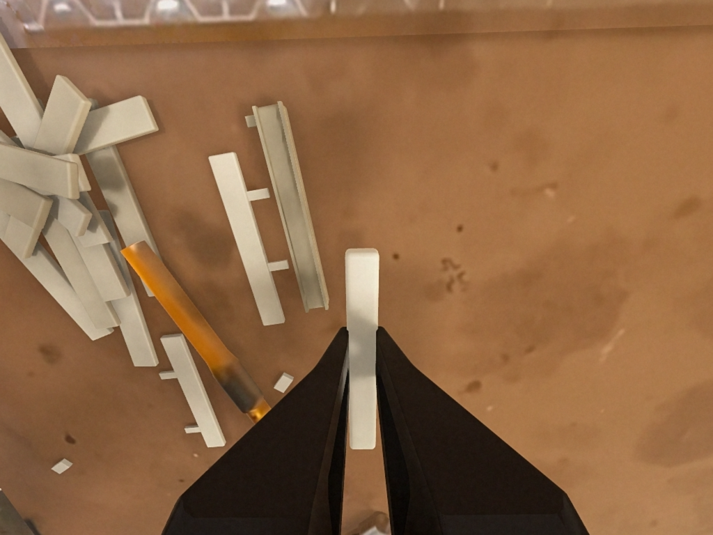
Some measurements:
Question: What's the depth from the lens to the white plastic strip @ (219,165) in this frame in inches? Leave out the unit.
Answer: 4.8

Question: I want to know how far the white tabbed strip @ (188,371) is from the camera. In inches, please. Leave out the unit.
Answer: 6.4

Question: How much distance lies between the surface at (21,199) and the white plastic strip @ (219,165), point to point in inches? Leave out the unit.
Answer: 2.8

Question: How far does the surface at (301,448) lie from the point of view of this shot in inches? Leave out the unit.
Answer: 1.9

